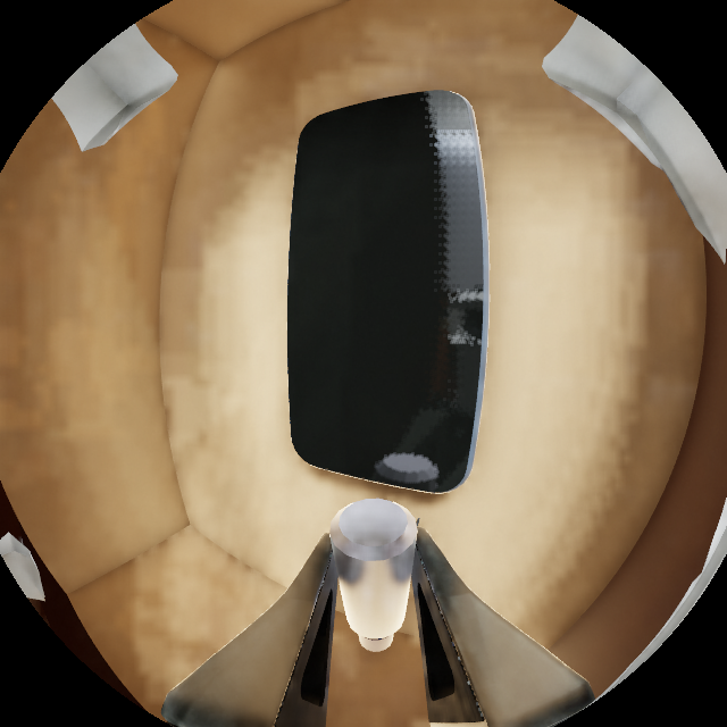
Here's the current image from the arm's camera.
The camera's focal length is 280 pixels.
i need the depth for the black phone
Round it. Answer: Roughly 8 cm
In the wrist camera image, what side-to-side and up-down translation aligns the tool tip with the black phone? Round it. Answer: 1 cm right and 8 cm up
